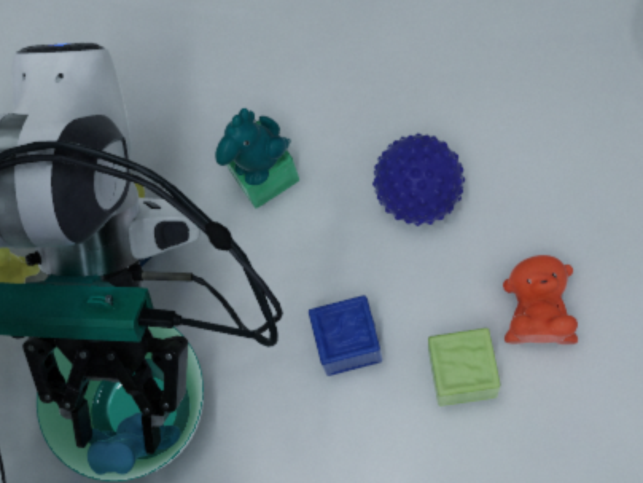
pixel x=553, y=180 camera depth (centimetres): 109.0
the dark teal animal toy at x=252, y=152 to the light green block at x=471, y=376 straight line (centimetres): 28.3
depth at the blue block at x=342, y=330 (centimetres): 100.9
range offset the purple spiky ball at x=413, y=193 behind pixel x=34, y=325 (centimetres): 20.4
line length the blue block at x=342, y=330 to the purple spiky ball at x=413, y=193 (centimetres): 14.0
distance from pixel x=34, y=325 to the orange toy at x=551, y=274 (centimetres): 46.9
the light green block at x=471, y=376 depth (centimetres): 98.3
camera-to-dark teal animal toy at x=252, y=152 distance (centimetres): 102.8
